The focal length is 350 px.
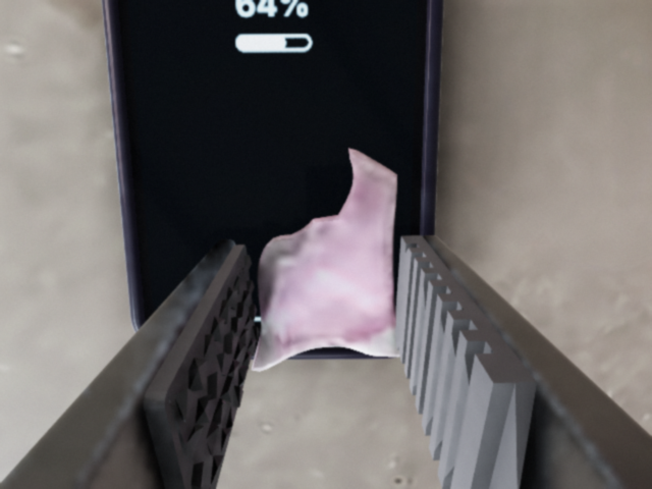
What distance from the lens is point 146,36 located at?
8.4cm

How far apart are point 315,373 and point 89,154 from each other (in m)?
0.09

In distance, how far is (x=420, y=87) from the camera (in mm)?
86

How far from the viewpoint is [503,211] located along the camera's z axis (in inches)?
3.98

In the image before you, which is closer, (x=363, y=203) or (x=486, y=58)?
(x=363, y=203)

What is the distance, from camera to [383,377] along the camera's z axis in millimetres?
109

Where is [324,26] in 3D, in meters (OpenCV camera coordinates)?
(0.000, -0.053, 0.084)

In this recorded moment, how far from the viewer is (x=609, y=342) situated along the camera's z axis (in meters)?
0.11

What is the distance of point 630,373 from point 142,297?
0.15 m

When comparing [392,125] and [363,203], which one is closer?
[363,203]

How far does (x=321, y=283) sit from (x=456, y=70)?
72 mm

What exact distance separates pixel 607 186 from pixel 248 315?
0.11m

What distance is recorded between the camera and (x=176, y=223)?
0.298 feet

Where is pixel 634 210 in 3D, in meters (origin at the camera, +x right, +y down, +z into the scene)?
(0.090, -0.010, 0.101)

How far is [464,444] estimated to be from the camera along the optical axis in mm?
38

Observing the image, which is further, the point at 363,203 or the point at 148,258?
the point at 148,258

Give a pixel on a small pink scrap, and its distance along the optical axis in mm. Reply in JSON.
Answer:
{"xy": [305, 282], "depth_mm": 69}

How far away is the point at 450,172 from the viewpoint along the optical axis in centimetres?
10.0
